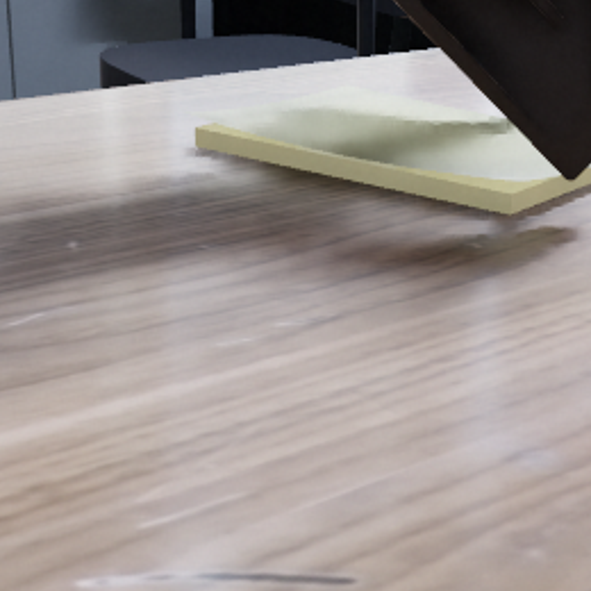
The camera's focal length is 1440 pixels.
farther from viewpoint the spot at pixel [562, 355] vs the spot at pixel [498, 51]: spot at pixel [498, 51]
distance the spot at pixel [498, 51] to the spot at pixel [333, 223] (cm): 6
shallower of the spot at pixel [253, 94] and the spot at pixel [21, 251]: spot at pixel [21, 251]
